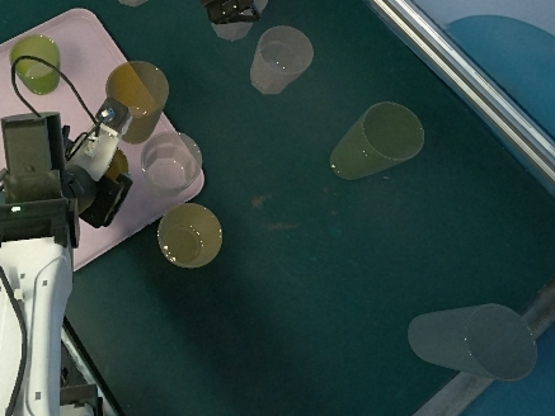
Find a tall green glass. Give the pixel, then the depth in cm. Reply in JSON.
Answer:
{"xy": [379, 130], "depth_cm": 78.2}

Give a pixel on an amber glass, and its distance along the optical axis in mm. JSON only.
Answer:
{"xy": [191, 230], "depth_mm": 730}

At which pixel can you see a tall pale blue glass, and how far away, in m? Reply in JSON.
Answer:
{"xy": [489, 349], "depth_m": 0.753}

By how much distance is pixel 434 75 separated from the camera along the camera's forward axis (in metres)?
0.949

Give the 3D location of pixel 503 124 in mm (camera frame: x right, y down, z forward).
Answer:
(317, -134, 845)

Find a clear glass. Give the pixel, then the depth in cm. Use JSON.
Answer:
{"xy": [182, 166], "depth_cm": 74.3}

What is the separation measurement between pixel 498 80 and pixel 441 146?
12.7cm

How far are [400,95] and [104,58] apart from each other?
19.58 inches

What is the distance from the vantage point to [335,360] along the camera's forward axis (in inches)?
30.06

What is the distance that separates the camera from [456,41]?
85.9 cm

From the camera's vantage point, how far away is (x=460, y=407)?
0.856 meters

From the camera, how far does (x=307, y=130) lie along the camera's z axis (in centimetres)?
83.2

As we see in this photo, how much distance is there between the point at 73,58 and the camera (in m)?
0.735

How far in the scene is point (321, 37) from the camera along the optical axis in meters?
0.881

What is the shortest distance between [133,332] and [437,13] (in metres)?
0.674

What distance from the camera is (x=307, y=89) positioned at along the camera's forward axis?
33.43 inches

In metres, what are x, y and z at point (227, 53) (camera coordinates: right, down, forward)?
(-0.086, -0.263, 0.822)
